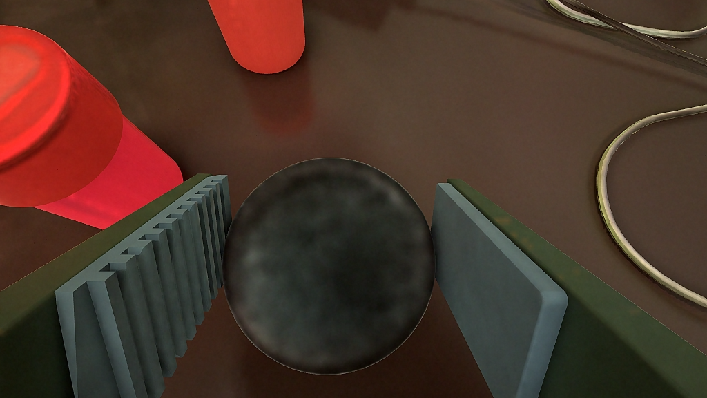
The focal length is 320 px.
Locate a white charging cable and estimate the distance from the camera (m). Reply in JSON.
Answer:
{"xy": [641, 262], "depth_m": 0.166}

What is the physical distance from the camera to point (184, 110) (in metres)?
0.181

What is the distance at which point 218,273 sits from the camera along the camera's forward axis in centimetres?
7.4

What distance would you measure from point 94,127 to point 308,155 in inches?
3.75

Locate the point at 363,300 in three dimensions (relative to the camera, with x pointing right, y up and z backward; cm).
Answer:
(0.2, -2.4, -7.6)

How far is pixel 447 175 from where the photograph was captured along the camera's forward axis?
180mm

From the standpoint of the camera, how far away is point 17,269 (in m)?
0.150

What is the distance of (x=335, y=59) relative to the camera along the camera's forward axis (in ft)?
0.650

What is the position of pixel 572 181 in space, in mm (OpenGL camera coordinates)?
(124, 10, -184)

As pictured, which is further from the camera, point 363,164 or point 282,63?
point 282,63

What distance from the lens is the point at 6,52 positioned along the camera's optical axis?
94 mm

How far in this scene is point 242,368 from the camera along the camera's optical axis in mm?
144

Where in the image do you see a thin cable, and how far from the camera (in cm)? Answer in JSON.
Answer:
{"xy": [688, 55], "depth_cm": 20.4}

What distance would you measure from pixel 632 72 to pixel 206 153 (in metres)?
0.270

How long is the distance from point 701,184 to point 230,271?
0.259 metres

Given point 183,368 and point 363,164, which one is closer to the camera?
point 363,164

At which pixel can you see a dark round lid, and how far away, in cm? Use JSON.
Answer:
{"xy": [344, 305], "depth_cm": 7.5}

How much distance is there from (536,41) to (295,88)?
0.161 m

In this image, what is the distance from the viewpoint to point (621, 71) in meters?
0.210

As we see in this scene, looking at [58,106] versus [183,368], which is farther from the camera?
[183,368]
